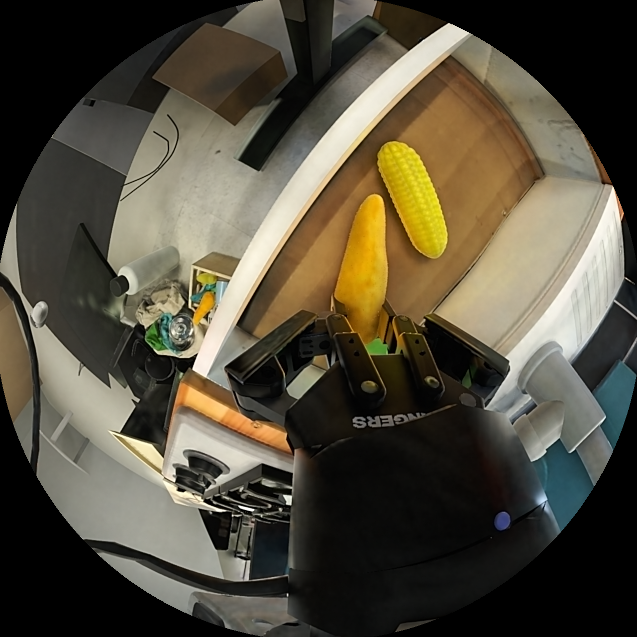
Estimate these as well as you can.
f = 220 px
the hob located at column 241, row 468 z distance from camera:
0.16 m
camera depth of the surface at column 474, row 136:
0.11 m
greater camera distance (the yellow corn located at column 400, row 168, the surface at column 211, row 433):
the surface at column 211, row 433
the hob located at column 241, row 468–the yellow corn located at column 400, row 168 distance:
0.26 m
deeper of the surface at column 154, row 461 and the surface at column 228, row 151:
the surface at column 154, row 461
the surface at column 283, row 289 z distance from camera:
0.18 m
